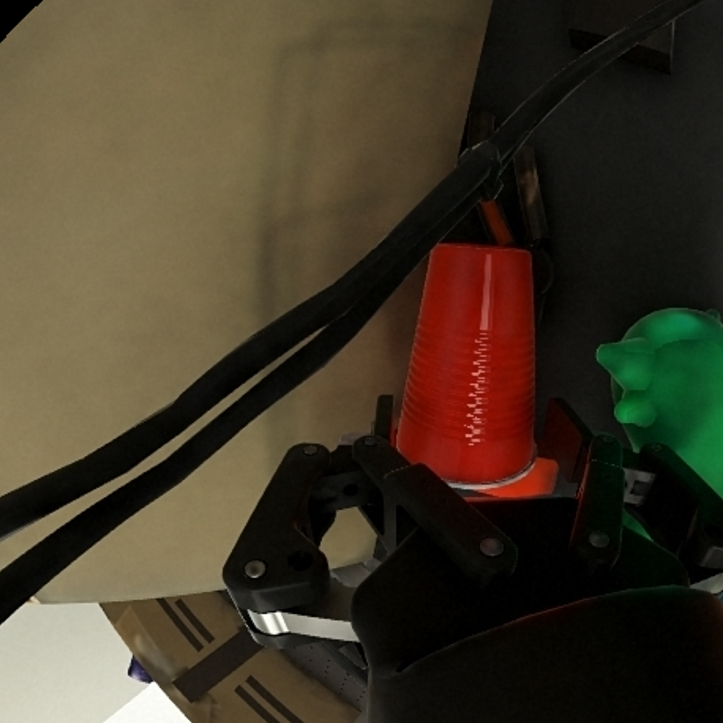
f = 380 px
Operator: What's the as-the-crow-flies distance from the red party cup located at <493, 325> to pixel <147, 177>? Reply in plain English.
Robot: The vector from the red party cup located at <493, 325> to pixel <147, 177> has a length of 143 millimeters.
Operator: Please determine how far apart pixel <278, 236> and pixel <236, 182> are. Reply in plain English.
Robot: The segment joining pixel <278, 236> and pixel <236, 182> has a length of 28 millimeters.
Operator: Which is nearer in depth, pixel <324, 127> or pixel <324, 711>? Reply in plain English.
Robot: Weighing pixel <324, 127> against pixel <324, 711> for camera distance, the nearer is pixel <324, 127>.
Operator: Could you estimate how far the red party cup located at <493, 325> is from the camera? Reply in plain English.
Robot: The red party cup located at <493, 325> is at a depth of 140 millimeters.
